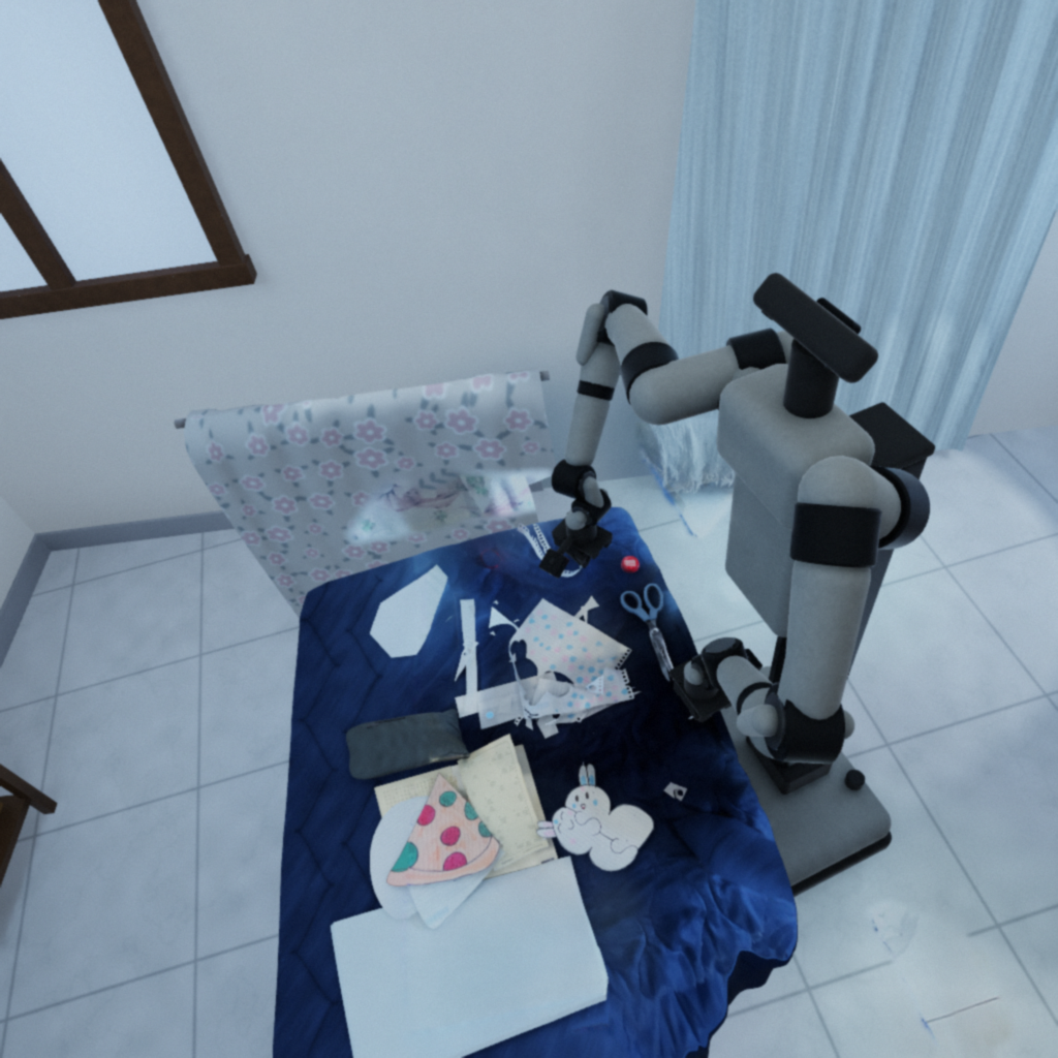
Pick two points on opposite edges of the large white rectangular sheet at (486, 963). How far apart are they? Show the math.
True span ≈ 38.1 cm
Opposite edges: (344, 1004), (593, 934)
Span in pixels = √((593 - 344)² + (1004 - 934)²) = 259 px
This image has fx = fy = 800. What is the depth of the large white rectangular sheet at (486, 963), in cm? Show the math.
Distance from the camera = focal length × true span / span in pixels = 800 × 38.1 / 259 = 117.7 cm
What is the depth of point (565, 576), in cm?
160.0
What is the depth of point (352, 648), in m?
1.618
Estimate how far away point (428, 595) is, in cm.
167.8
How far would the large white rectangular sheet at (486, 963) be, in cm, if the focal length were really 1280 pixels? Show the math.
Distance from the camera = focal length × true span / span in pixels = 1280 × 38.1 / 259 = 188.3 cm
